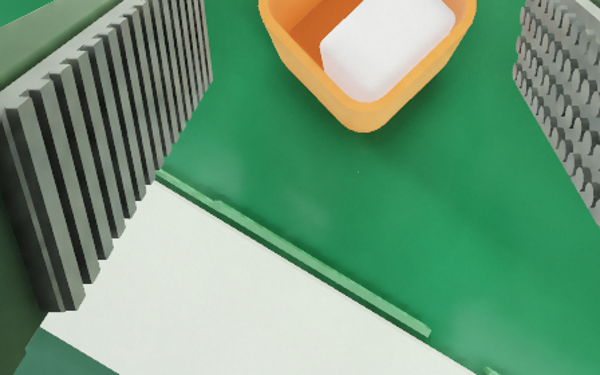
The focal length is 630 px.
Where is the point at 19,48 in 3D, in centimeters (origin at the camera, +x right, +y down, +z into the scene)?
(-2.7, -1.3, 6.5)

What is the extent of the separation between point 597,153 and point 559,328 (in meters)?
0.09

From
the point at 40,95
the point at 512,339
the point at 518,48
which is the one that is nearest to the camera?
the point at 40,95

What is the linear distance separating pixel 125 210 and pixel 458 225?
0.296ft

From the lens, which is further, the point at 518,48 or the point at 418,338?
the point at 418,338

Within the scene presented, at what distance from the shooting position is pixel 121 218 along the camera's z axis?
0.08 meters

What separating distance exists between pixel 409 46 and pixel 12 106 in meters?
0.08

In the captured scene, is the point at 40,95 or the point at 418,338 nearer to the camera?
the point at 40,95

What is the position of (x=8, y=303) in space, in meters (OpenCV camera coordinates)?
(-0.025, 0.010, 0.059)

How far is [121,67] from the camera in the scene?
0.251 ft

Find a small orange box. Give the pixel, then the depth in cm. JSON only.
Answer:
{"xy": [374, 0], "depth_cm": 12.0}

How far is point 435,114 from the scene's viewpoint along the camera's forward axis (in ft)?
0.49

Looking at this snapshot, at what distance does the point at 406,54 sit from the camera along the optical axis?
0.391ft

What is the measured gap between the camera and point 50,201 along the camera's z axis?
0.196 feet

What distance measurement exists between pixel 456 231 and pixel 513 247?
1.4 centimetres

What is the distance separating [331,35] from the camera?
12.1cm

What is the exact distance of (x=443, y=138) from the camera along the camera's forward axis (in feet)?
0.49

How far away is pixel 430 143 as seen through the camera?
0.15 metres
